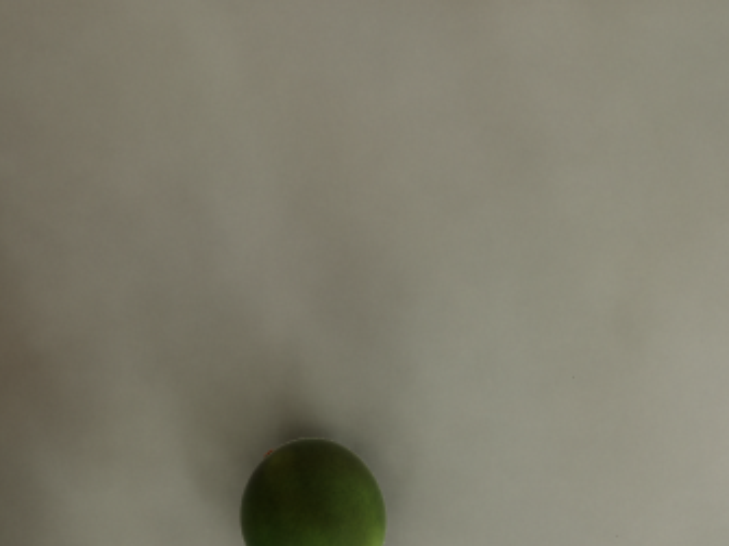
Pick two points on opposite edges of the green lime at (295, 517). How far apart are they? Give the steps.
Actual size ≈ 5.6 cm
Endpoints: (239, 517), (386, 517)
Size in the image = 386 − 239 = 147 px
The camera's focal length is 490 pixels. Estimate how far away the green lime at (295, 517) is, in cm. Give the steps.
Depth = focal length × actual size ÷ size in the image = 490 × 5.6 ÷ 147 = 18.7 cm
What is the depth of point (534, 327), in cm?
22.9
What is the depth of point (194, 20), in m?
0.23
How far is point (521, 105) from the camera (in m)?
0.23
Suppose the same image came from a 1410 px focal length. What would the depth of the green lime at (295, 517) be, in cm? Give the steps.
Depth = focal length × actual size ÷ size in the image = 1410 × 5.6 ÷ 147 = 53.7 cm
